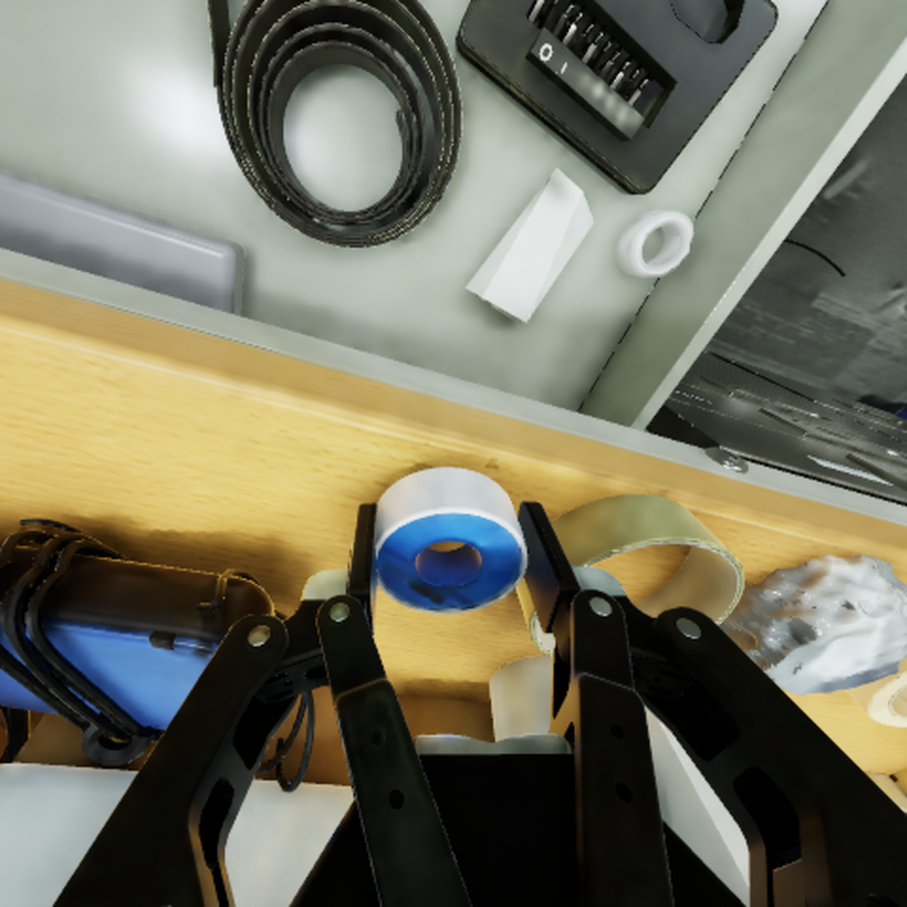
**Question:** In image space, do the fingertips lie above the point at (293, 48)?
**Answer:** no

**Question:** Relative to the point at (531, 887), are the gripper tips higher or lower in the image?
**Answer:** higher

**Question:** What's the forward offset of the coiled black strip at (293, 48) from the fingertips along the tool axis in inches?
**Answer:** 5.9 inches

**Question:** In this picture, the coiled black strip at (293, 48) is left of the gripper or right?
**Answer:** left

